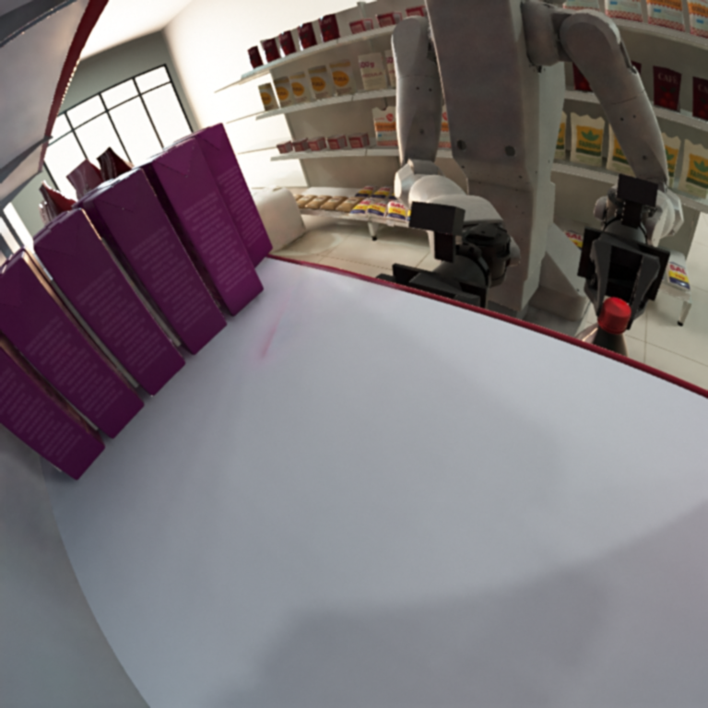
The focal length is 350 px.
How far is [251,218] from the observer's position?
0.976 ft

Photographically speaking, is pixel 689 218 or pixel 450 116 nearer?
pixel 450 116

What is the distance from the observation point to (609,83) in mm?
408

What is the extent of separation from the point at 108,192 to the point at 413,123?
74.6 cm

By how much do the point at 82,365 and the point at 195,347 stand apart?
0.09 meters

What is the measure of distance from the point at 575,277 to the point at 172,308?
114.2cm

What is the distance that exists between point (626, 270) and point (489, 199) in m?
0.58

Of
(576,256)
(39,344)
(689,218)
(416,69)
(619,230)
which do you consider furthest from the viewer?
(689,218)

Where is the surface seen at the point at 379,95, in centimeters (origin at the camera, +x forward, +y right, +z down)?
(145.3, 12.9, -131.3)

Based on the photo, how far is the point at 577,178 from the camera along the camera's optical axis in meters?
1.40

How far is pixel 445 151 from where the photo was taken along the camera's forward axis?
4.952ft

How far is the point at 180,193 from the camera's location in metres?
0.20

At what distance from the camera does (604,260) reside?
273mm

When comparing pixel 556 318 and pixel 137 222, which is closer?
pixel 137 222

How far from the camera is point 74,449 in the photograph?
18.3 cm

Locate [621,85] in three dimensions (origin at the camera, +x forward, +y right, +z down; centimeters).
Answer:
(39.3, 51.4, -51.6)

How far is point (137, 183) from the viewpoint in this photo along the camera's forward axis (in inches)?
6.66

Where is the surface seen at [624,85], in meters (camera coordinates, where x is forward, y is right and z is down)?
(0.389, 0.520, -0.516)

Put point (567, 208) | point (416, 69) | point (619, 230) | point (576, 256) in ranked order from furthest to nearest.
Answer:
point (567, 208) → point (576, 256) → point (416, 69) → point (619, 230)

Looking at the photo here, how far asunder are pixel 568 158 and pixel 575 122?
0.21 m

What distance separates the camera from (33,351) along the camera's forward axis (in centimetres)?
14.8

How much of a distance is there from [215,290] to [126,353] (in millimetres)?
82

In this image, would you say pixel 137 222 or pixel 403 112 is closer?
pixel 137 222
